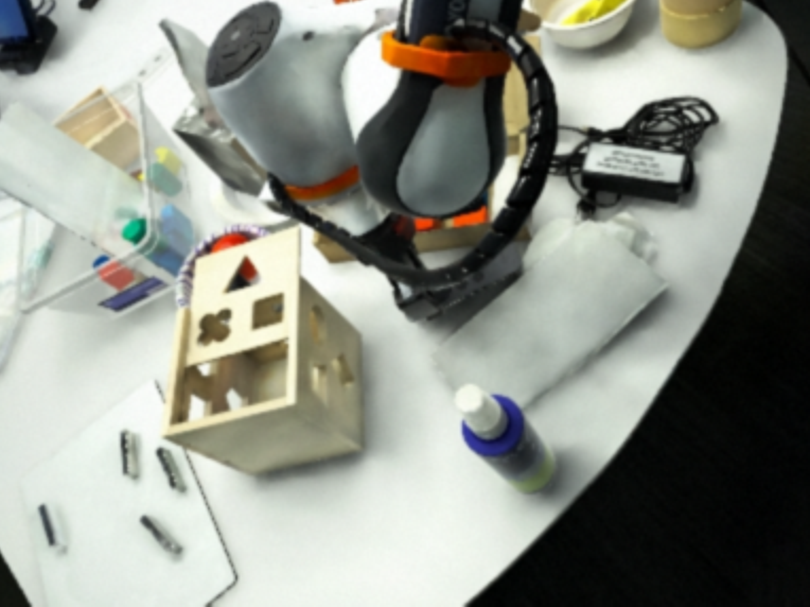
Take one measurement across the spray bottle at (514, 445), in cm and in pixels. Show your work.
Physical size ≈ 4.6 cm
Edges: (490, 466), (534, 429)
Size in the image = √((534 − 490)² + (466 − 429)²) = 57 px
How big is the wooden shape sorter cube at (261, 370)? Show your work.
Physical size ≈ 25.0 cm
Edges: (261, 237), (261, 473)
Size in the image = 473 − 237 = 236 px
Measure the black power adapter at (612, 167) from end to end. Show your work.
Physical size ≈ 13.3 cm
Edges: (570, 160), (692, 180)
Size in the image = √((692 − 570)² + (180 − 160)²) = 124 px
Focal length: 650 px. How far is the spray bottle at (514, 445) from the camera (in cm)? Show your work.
Depth = focal length × physical size / size in the image = 650 × 4.6 / 57 = 52.5 cm
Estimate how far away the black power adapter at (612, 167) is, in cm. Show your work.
Depth = focal length × physical size / size in the image = 650 × 13.3 / 124 = 69.7 cm
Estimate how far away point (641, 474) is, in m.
1.337
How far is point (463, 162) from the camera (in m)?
0.406
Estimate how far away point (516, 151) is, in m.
0.793
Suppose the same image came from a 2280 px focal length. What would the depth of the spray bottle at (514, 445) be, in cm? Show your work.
Depth = focal length × physical size / size in the image = 2280 × 4.6 / 57 = 184.0 cm
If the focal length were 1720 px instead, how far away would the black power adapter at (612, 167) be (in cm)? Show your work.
Depth = focal length × physical size / size in the image = 1720 × 13.3 / 124 = 184.5 cm
